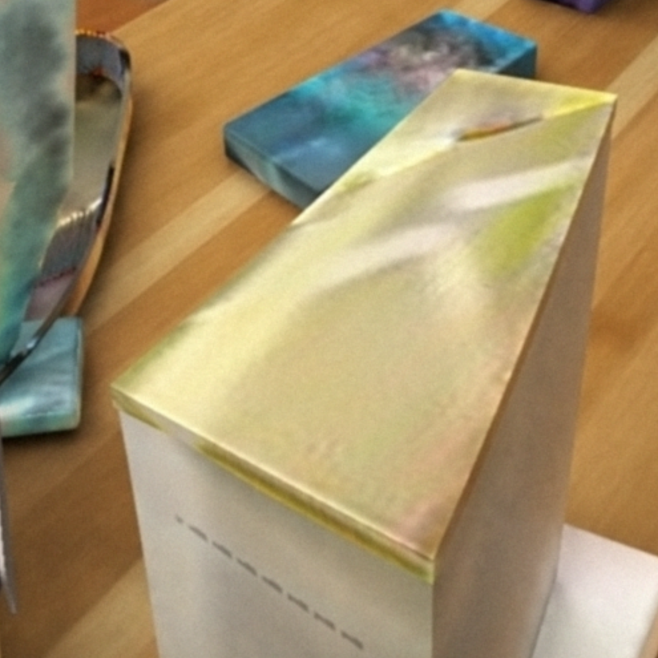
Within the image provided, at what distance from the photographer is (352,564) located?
20.5cm

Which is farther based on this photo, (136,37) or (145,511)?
(136,37)

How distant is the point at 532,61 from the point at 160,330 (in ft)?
0.98

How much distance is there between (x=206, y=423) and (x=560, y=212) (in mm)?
86

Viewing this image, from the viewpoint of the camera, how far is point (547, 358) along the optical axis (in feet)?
0.83

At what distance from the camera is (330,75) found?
2.287ft

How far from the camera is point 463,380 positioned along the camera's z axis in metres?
0.22

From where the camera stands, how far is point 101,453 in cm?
50.0

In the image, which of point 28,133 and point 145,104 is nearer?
point 28,133

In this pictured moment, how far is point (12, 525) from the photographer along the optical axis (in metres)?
0.47

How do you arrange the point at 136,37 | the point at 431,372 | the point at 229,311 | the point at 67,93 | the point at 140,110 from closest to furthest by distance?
1. the point at 431,372
2. the point at 229,311
3. the point at 67,93
4. the point at 140,110
5. the point at 136,37

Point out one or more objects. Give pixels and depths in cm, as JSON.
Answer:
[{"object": "white box", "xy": [388, 610], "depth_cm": 20.4}]

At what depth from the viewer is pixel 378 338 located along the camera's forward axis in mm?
229

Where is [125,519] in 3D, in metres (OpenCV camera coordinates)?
(-0.077, 0.071, 0.473)

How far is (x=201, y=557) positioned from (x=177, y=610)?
0.084 ft

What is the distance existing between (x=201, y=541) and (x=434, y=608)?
0.06 m

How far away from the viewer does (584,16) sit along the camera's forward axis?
0.79 m

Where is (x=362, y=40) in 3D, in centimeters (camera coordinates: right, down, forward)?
(2.1, -18.2, 77.5)
